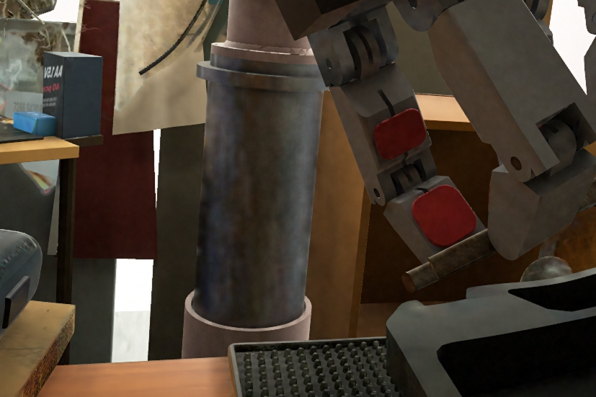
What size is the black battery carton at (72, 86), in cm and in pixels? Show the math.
Physical size ≈ 15.4 cm
Endpoints: (71, 138), (73, 51)
Size in pixels = √((73 − 71)² + (138 − 51)²) = 87 px
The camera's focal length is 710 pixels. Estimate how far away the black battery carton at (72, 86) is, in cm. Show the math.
Depth = focal length × physical size ÷ size in pixels = 710 × 15.4 ÷ 87 = 125.7 cm
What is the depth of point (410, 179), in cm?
39.9
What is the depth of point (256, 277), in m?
0.82
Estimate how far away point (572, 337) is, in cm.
42.3
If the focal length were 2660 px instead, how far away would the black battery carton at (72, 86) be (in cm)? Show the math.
Depth = focal length × physical size ÷ size in pixels = 2660 × 15.4 ÷ 87 = 470.9 cm
